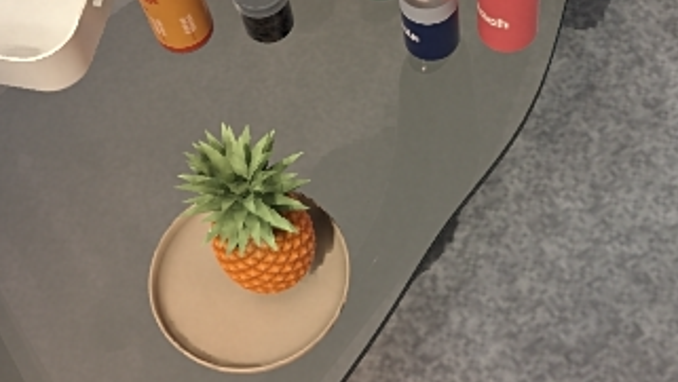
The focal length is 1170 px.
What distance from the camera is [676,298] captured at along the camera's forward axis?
1511mm

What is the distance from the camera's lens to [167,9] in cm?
123.4

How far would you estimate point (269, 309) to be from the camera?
3.787ft

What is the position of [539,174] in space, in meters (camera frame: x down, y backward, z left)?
(-0.023, -1.616, -0.278)

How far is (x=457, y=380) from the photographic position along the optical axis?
1498 millimetres

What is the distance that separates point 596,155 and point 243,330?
2.225ft

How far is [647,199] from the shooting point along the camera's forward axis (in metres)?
1.579

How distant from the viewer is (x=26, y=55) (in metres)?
1.328

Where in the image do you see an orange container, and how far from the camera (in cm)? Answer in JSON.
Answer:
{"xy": [184, 30], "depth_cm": 127.1}

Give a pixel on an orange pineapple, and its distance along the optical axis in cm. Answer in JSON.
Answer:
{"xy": [281, 243], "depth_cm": 106.8}

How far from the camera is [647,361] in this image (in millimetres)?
1478

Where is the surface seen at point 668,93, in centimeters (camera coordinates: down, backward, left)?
(-13.7, -164.8, -46.6)

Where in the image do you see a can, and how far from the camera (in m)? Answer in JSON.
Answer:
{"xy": [431, 41], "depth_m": 1.224}

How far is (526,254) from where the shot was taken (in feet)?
5.134
